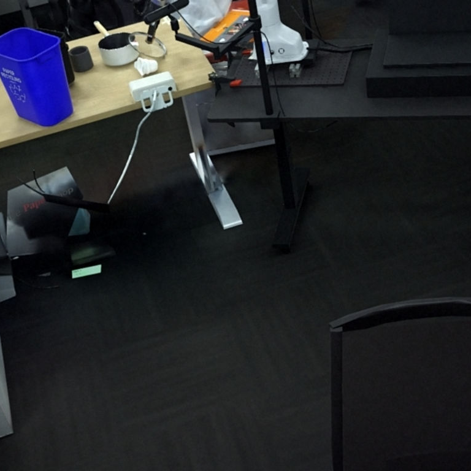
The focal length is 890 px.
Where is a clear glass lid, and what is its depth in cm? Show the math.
Location: (148, 48)
Endpoints: (128, 38), (166, 51)
Apparent size = sqrt((166 - 128)**2 + (51 - 38)**2) = 40 px
Actual size ~ 16.7 cm
Distance from the camera = focal length * actual size / apparent size = 890 * 16.7 / 40 = 371.6 cm
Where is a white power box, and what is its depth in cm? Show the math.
Location: (149, 83)
Endpoints: (133, 98), (176, 86)
Apparent size = sqrt((176 - 133)**2 + (98 - 86)**2) = 45 px
Actual size ~ 17.3 cm
Distance from the camera = focal length * actual size / apparent size = 890 * 17.3 / 45 = 342.2 cm
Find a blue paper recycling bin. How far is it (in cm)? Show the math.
Location: (27, 81)
Endpoints: (14, 29), (61, 121)
Apparent size = sqrt((61 - 14)**2 + (121 - 29)**2) = 103 px
Actual size ~ 40.7 cm
Distance from the camera = focal length * actual size / apparent size = 890 * 40.7 / 103 = 351.7 cm
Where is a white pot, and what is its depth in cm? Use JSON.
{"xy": [122, 53], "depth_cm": 375.9}
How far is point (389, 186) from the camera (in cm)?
410.6
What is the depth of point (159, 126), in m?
4.826
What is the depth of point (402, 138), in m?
4.396
